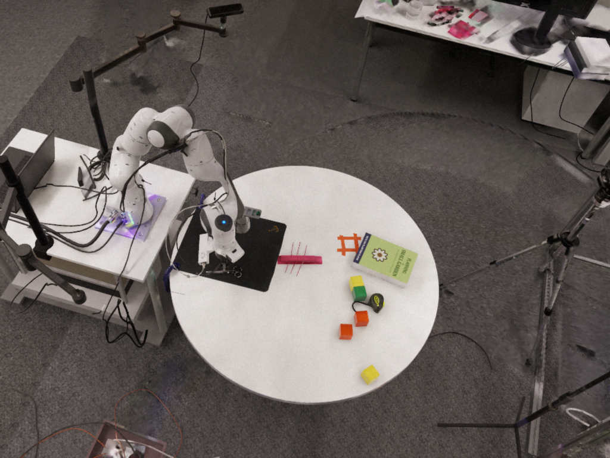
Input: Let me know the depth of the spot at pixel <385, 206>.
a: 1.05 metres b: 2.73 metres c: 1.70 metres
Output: b: 2.73 metres
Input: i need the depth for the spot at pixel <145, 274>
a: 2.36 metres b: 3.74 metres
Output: a: 2.36 metres
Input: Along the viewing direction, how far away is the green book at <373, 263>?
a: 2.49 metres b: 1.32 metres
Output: a: 2.49 metres
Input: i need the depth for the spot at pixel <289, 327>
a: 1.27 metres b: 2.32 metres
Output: b: 2.32 metres
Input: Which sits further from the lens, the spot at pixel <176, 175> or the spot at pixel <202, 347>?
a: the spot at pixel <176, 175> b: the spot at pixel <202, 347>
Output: a: the spot at pixel <176, 175>
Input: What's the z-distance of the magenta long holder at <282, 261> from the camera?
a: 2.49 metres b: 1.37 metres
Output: a: 2.49 metres
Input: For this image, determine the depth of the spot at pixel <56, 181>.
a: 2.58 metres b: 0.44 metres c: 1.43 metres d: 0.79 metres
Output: a: 2.58 metres
